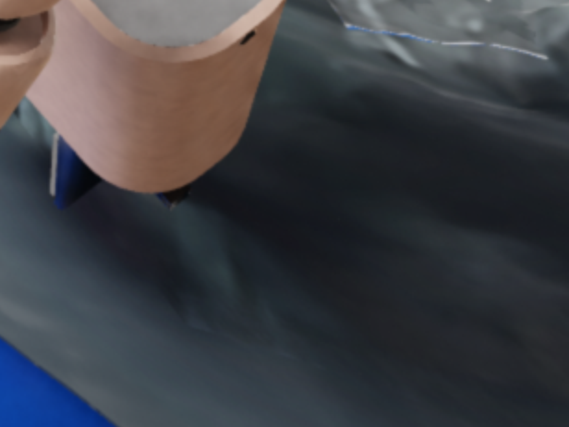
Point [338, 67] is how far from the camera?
831 mm
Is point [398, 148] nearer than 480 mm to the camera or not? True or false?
false
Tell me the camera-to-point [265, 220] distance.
802 mm
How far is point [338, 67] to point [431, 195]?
59 mm
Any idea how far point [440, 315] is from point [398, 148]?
59 mm
